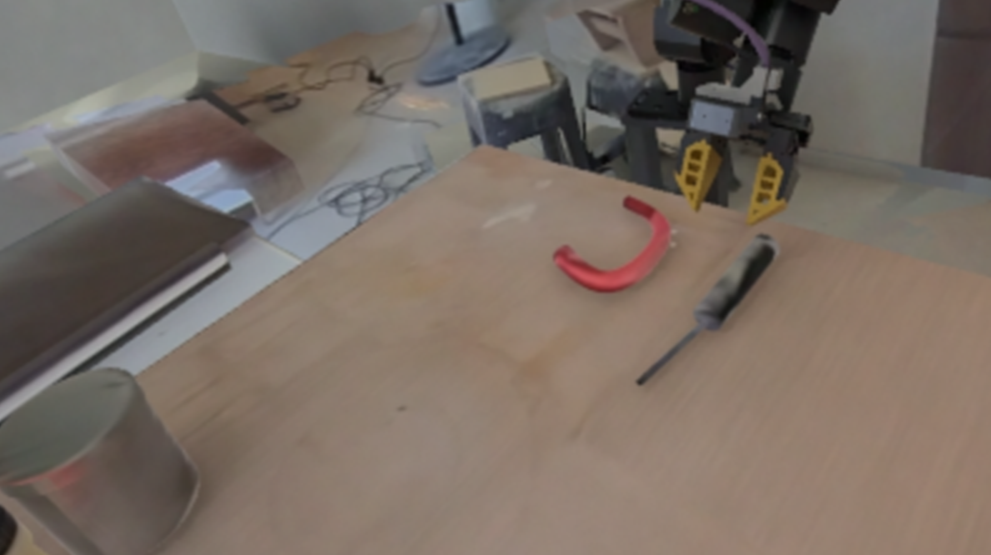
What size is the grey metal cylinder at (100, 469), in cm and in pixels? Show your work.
Actual span ≈ 14.5 cm
Endpoints: (30, 399), (168, 537)
Span in the image = sqrt((168 - 30)^2 + (537 - 399)^2) = 195 px
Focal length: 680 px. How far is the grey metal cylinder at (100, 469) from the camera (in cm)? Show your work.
Distance from the camera = focal length * actual span / span in the image = 680 * 14.5 / 195 = 50.6 cm
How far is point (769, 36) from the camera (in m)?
0.586
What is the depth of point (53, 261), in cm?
91.1
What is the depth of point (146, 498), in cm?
49.1
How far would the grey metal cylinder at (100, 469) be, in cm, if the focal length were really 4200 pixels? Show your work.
Distance from the camera = focal length * actual span / span in the image = 4200 * 14.5 / 195 = 312.3 cm
